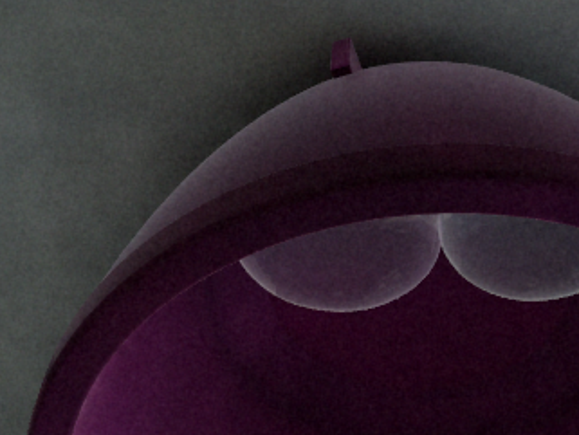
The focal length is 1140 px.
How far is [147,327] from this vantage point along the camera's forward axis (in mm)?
98

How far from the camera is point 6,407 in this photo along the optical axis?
127 mm

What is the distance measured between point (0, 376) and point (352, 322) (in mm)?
40

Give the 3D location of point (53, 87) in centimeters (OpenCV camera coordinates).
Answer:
(-2.1, -1.2, 10.5)

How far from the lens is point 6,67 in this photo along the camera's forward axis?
10.4 centimetres

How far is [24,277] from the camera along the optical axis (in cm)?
11.7

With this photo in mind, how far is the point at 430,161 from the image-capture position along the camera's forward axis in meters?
0.067

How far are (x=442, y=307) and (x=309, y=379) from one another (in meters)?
0.016

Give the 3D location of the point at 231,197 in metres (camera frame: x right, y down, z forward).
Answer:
(-0.004, -0.001, 0.070)

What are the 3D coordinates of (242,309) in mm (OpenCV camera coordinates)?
(-4, 9, 110)

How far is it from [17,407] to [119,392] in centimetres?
3.6

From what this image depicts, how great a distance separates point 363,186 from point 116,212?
5.0cm

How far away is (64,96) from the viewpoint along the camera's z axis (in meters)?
0.105

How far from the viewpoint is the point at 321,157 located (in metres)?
0.070

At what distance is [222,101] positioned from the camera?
0.342ft

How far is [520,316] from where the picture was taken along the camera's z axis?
110 mm

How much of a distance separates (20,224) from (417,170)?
58 mm
